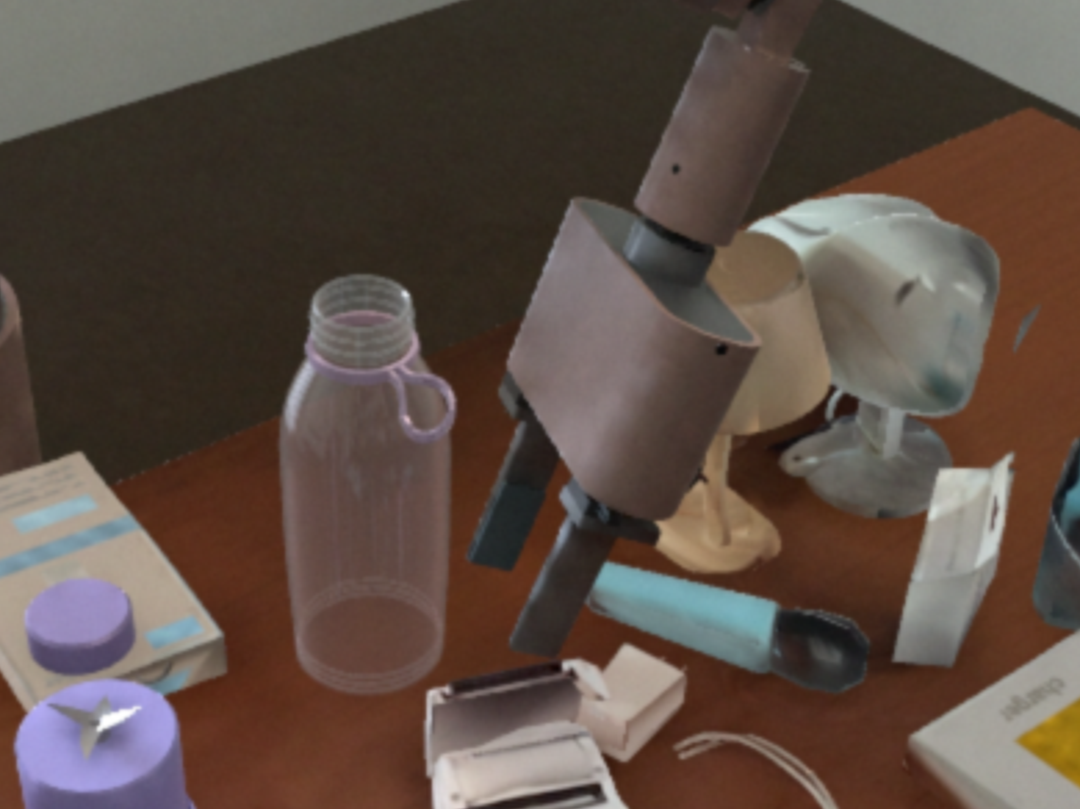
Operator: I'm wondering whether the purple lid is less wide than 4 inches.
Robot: Yes.
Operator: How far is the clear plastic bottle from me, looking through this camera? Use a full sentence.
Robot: The estimated depth of the clear plastic bottle from the camera is 34.7 inches.
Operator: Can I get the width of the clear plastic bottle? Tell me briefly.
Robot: The clear plastic bottle is roughly 3.1 inches across.
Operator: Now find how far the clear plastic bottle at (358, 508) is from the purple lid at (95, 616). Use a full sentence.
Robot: The distance separating the purple lid at (95, 616) and the clear plastic bottle at (358, 508) is roughly 6.0 inches.
